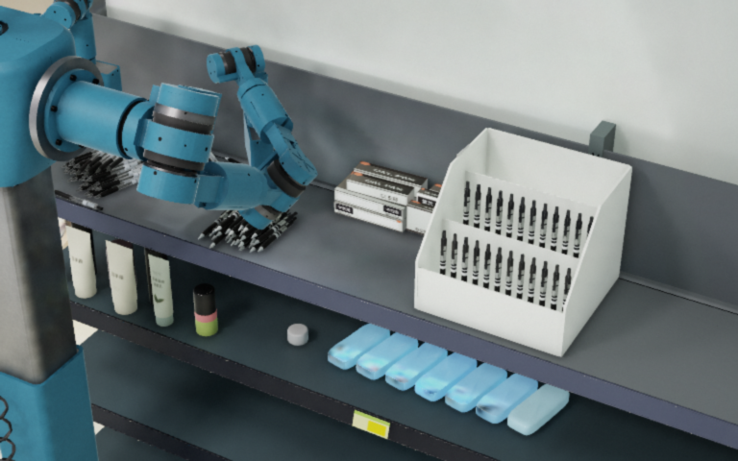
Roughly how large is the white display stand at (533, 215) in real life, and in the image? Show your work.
Real size ≈ 37.9 cm
Opposite edges: (494, 335), (557, 146)
Size in the image = √((557 − 494)² + (335 − 146)²) = 199 px
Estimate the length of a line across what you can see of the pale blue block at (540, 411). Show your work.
Real size ≈ 6.1 cm
Opposite edges: (528, 397), (548, 420)
Size in the image = √((548 − 528)² + (420 − 397)²) = 30 px
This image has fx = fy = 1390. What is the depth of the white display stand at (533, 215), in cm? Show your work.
Depth = focal length × real size ÷ size in the image = 1390 × 37.9 ÷ 199 = 264.7 cm
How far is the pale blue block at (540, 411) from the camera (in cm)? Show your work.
Depth = focal length × real size ÷ size in the image = 1390 × 6.1 ÷ 30 = 282.6 cm
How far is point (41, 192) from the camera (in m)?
2.466
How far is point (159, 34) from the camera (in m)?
2.996
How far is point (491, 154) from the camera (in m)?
2.677
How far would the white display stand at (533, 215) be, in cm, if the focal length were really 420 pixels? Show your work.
Depth = focal length × real size ÷ size in the image = 420 × 37.9 ÷ 199 = 80.0 cm
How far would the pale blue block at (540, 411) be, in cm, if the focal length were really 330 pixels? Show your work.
Depth = focal length × real size ÷ size in the image = 330 × 6.1 ÷ 30 = 67.1 cm
